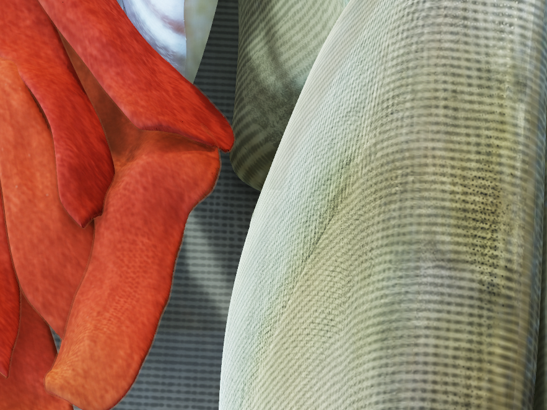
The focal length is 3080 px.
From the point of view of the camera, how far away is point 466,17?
2.019 m

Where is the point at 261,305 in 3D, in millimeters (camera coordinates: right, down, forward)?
(-8, 69, 2114)

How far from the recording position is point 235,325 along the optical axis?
7.199 feet

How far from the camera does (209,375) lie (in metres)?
2.417

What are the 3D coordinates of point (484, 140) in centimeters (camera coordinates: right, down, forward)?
(13.6, -4.1, 198.4)

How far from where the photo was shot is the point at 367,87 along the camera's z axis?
2.035 meters

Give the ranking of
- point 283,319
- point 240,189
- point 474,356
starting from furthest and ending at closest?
point 240,189
point 283,319
point 474,356

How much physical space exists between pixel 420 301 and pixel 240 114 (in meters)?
0.524

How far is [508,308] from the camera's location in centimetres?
193.2

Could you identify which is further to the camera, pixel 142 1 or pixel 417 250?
pixel 142 1

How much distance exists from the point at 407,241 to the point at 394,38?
6.19 inches

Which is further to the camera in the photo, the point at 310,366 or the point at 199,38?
the point at 199,38

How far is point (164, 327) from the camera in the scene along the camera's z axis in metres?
2.434

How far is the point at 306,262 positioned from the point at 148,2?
0.359m

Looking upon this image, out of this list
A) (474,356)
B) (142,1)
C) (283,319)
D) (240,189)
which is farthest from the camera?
(240,189)

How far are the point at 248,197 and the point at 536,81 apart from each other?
514 millimetres

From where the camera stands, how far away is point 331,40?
217.1 centimetres

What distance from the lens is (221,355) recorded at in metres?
2.425

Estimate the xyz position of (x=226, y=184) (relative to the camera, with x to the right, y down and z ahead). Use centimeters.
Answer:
(-3.8, -1.7, 249.6)

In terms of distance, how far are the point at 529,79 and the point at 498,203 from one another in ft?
0.325

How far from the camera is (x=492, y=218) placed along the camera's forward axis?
6.422 feet

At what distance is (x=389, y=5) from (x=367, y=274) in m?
0.207

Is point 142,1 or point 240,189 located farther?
point 240,189
